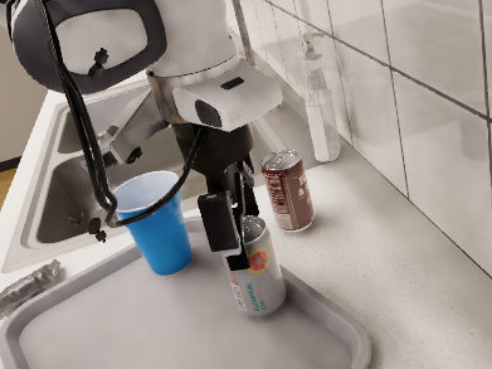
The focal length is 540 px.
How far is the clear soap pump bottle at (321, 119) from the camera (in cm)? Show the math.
Real size ≈ 15.9 cm
Endpoints: (313, 69), (329, 161)
Size in pixels = sqrt((329 - 313)^2 + (161 - 69)^2) = 93 px
Depth = focal length * real size / size in pixels = 540 * 15.9 / 93 = 92.3 cm
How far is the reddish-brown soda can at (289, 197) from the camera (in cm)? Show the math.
Real size ≈ 11.5 cm
Endpoints: (278, 151), (298, 231)
Size in pixels = sqrt((298 - 278)^2 + (231 - 151)^2) = 82 px
Depth = focal length * real size / size in pixels = 540 * 11.5 / 82 = 75.7 cm
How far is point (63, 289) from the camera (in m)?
0.720
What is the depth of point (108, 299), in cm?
70.2
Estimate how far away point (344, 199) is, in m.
0.811
